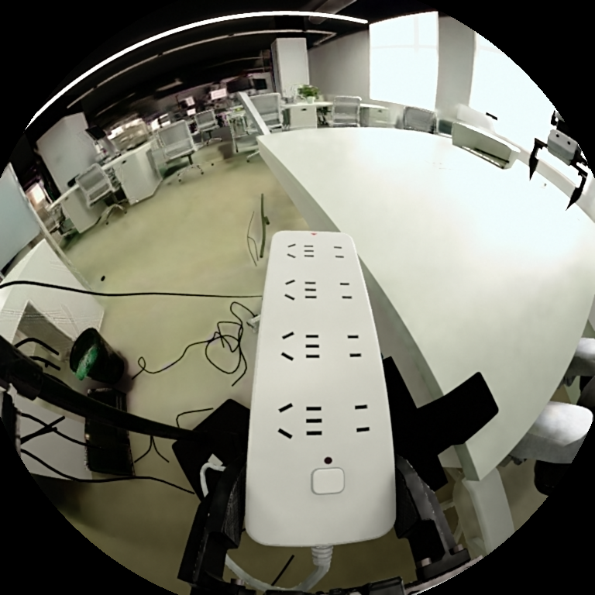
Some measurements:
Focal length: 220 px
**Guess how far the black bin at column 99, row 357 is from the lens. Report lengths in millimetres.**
688 mm

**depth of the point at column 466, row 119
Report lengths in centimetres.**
69.7 cm

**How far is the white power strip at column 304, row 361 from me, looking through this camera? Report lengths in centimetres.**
11.0 cm

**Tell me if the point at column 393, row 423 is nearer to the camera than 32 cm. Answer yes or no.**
yes

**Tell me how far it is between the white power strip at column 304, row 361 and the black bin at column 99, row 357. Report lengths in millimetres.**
1095 mm

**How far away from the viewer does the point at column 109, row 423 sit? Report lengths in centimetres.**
25.0 cm

